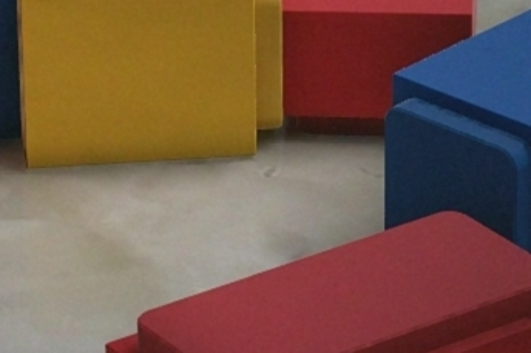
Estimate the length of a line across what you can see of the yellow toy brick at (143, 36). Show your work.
Real size ≈ 4.4 cm
Edges: (18, 44), (282, 29)
Apparent size = sqrt((282 - 18)^2 + (44 - 29)^2) = 264 px
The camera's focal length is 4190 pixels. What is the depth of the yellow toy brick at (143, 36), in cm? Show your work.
Distance from the camera = focal length * real size / apparent size = 4190 * 4.4 / 264 = 69.8 cm
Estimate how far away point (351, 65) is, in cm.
69.3
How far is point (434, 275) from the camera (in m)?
0.606
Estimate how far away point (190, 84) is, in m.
0.690
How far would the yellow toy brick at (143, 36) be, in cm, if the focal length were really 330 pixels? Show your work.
Distance from the camera = focal length * real size / apparent size = 330 * 4.4 / 264 = 5.5 cm
